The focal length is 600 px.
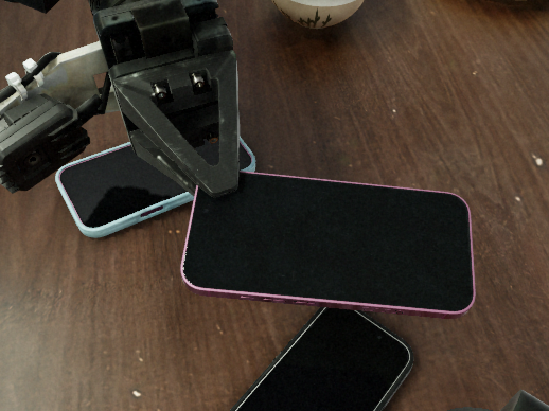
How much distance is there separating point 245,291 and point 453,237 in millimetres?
112

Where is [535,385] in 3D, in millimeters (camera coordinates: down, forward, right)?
(127, 401, 185)

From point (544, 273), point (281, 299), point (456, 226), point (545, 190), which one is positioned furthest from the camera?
point (545, 190)

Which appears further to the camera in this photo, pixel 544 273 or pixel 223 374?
pixel 544 273

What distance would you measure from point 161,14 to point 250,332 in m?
0.218

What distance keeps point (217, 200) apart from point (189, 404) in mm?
154

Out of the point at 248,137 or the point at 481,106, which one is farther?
the point at 481,106

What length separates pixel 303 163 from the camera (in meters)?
0.525

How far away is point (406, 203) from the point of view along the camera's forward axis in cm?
31.5

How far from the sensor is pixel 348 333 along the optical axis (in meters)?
0.409

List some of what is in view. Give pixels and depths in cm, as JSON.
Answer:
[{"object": "light blue phone case", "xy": [107, 231], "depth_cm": 46.4}, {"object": "pink-framed phone", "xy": [412, 263], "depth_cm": 29.7}, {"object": "black phone", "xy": [320, 365], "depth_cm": 39.4}]

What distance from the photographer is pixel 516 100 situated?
23.19 inches

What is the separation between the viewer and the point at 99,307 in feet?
1.415

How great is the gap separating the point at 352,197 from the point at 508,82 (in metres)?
0.372

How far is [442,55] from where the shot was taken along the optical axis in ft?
2.061

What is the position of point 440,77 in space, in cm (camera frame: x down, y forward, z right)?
(-13.0, 60.5, 17.0)

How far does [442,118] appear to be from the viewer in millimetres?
568

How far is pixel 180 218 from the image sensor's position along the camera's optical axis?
48.3cm
